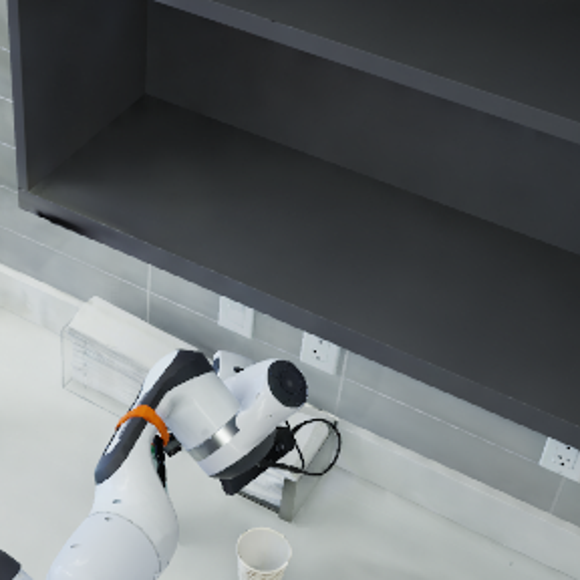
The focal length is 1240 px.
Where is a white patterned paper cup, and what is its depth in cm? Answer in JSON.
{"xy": [272, 550], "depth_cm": 204.8}
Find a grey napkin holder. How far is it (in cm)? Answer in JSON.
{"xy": [305, 488], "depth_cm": 217.4}
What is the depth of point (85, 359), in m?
2.36
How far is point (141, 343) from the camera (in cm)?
224.7
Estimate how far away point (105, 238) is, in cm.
178.0
